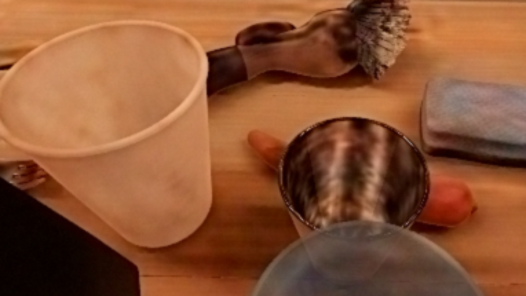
**Question:** Which way, and how far, should the hand shift sideways to be centered on the white cup at [153, 161]? Answer in a sentence.
**Answer:** The left/right gap between the gripper fingers and the white cup at [153, 161] measures 7.7 centimetres to the left.

**Question:** How far across, left or right, is the sponge from the jaws? Answer in a sentence.
**Answer:** Taken left-right from the claw, the sponge is located 12.5 centimetres to the right.

**Question:** Is the spot at [186, 238] less than 10 centimetres from the gripper's fingertips?
**Answer:** No.

**Question:** To grab the spot at [510, 282], do I steer left or right? Answer in a sentence.
**Answer:** Relative to my fingers, the spot at [510, 282] is on my right.

**Question:** Tell me how much farther the gripper must advance to line up with the white cup at [153, 161]. Answer in a sentence.
**Answer:** In the pointing direction, the distance still to close between the jaws and the white cup at [153, 161] is 10.8 centimetres.

**Question:** remaining end effector advance to the sponge? Answer in a sentence.
**Answer:** Along the gripper's pointing direction, the sponge lies ahead of the fingertips by 20.6 centimetres.

**Question:** Quick one: depth of the spot at [510, 282]? Answer in a sentence.
**Answer:** The spot at [510, 282] sits 23.9 centimetres from the camera.

